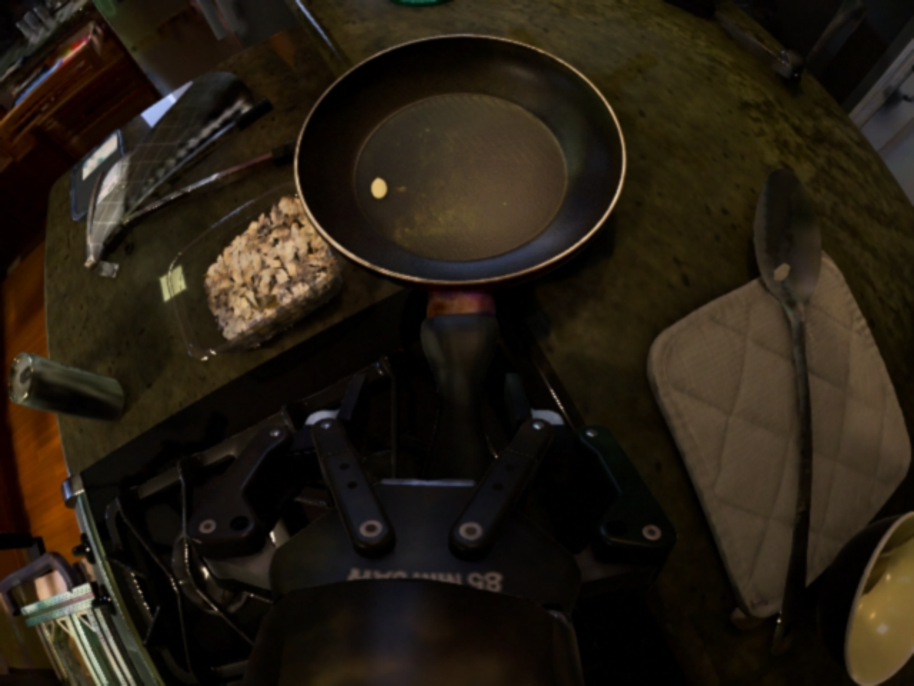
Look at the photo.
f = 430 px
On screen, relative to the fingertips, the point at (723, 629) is lower.
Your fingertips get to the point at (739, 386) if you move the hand 18.1 cm to the right, 1.6 cm down and 1.9 cm forward.
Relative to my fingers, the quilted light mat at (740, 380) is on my right.
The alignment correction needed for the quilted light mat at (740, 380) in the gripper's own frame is 18.3 cm to the right and 1.3 cm down.
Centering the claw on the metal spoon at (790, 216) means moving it 25.1 cm to the right and 8.5 cm up.
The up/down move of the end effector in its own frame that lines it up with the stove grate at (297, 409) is 10.7 cm down.
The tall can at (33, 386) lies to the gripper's left.
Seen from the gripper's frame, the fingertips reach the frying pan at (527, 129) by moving 5.9 cm to the right, 12.2 cm up and 14.0 cm forward.
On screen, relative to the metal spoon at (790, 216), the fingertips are lower.
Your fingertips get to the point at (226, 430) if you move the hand 23.2 cm to the left, 15.0 cm down and 15.4 cm forward.
